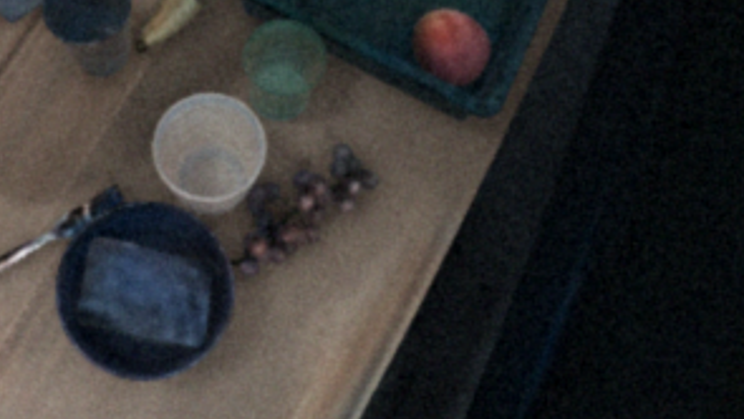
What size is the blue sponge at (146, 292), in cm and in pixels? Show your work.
True size ≈ 10.2 cm
Edges: (83, 280), (208, 305)
Size in the image = √((208 - 83)² + (305 - 280)²) = 127 px
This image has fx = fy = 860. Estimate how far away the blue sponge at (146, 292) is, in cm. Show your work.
Depth = focal length × true size / size in the image = 860 × 10.2 / 127 = 69.1 cm
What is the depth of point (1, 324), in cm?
71.4
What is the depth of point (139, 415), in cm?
70.4
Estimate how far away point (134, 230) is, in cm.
71.4
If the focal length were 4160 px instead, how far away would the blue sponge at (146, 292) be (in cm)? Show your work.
Depth = focal length × true size / size in the image = 4160 × 10.2 / 127 = 334.1 cm
